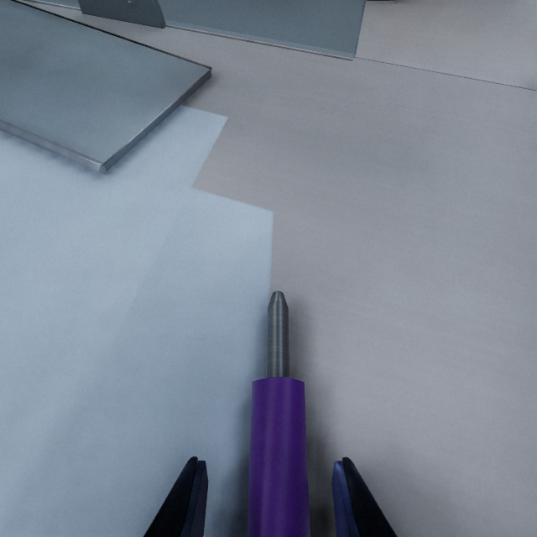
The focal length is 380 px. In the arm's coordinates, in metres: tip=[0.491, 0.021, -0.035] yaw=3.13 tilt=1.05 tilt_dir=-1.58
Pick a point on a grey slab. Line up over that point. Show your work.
Grey slab: pixel (39, 67)
Going straight down, the gripper lands at: (270, 474)
Gap right in the picture ≈ -0.121 m
Gap up in the picture ≈ 0.190 m
Picture right, in the arm's axes = (cos(yaw), sin(yaw)) = (cos(3.13), sin(3.13)) = (-1.000, 0.012)
Picture up, in the arm's axes = (-sin(yaw), cos(yaw)) = (-0.012, -1.000)
Move = gap right × picture right + gap up × picture up = -0.121 × (-1.000, 0.012) + 0.190 × (-0.012, -1.000) = (0.119, -0.191) m
Target = tip + move = (0.491, 0.021) + (0.119, -0.191) = (0.610, -0.170) m
Distance to move = √(0.119² + (-0.191)²) = 0.225 m
Lined up already (within 0.02 m)? 0.225 ≥ 0.02, so no
